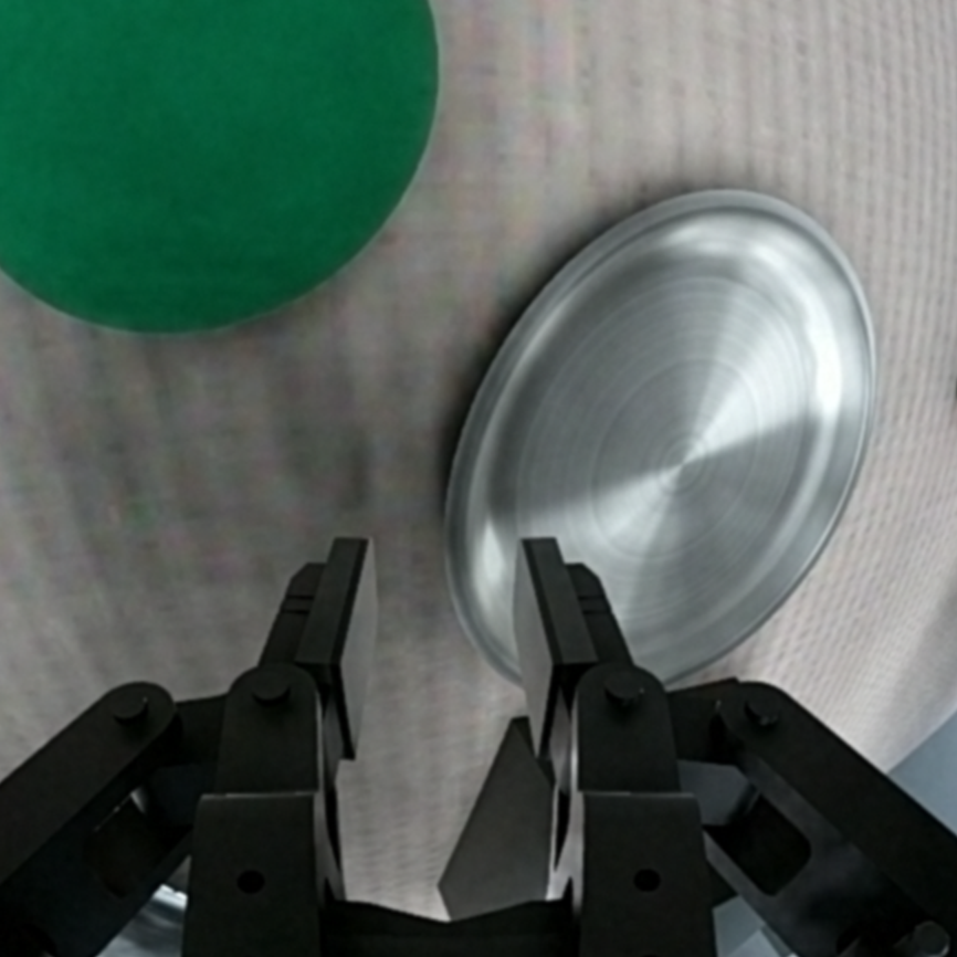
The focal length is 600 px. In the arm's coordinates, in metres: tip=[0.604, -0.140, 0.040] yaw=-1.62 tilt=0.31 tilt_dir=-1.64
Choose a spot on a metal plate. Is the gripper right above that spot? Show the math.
Metal plate: at (718, 446)
Spot straight below the gripper: (407, 526)
Offset right in the picture ≈ 0.089 m
Offset up in the picture ≈ 0.008 m
Picture right, in the arm's axes = (cos(yaw), sin(yaw)) = (cos(-1.62), sin(-1.62)) = (-0.049, -0.999)
Picture up, in the arm's axes = (-sin(yaw), cos(yaw)) = (0.999, -0.049)
Move = offset right × picture right + offset up × picture up = 0.089 × (-0.049, -0.999) + 0.008 × (0.999, -0.049) = (0.004, -0.089) m
New position = tip + move = (0.604, -0.140) + (0.004, -0.089) = (0.608, -0.229) m
Distance to move = √(0.004² + (-0.089)²) = 0.089 m
Lined up (within 0.02 m)? 0.089 ≥ 0.02, so no
